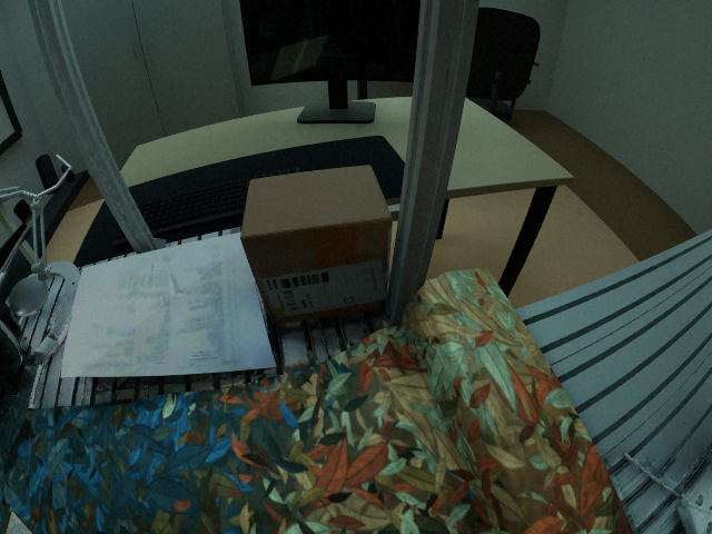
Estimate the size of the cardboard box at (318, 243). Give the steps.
Real span ≈ 14.7 cm
Edges: (244, 253), (391, 235)
Span in pixels = √((391 − 244)² + (253 − 235)²) = 148 px
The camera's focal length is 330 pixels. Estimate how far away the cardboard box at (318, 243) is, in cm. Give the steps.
Depth = focal length × real span / span in pixels = 330 × 14.7 / 148 = 32.8 cm
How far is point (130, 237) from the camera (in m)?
0.423
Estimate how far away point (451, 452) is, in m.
0.288
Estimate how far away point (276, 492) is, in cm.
26.3
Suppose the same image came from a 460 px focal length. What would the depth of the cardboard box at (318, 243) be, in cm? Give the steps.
Depth = focal length × real span / span in pixels = 460 × 14.7 / 148 = 45.7 cm
